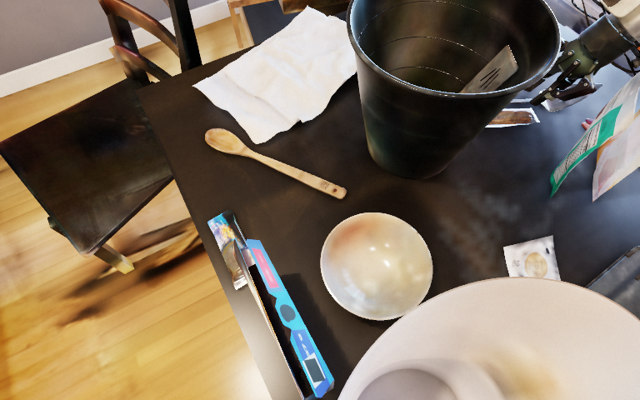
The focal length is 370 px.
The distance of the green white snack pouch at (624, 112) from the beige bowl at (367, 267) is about 17 in.
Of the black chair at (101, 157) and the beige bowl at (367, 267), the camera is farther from the black chair.
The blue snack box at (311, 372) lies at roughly 16 in from the camera.
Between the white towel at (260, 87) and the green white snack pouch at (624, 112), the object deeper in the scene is the white towel.
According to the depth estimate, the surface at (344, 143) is 29 in from the camera.
